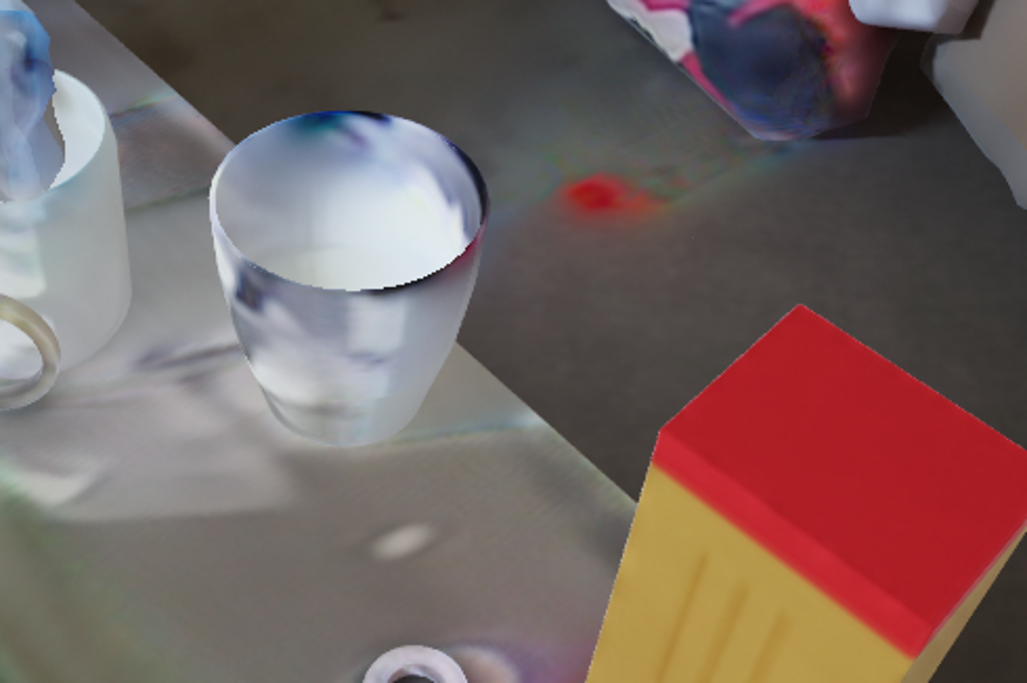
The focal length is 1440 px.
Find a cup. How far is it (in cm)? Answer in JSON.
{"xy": [395, 277], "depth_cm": 57.7}
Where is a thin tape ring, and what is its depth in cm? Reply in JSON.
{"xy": [38, 382], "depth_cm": 55.4}
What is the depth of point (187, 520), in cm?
53.7
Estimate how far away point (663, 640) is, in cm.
40.4
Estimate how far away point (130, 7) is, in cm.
215.3
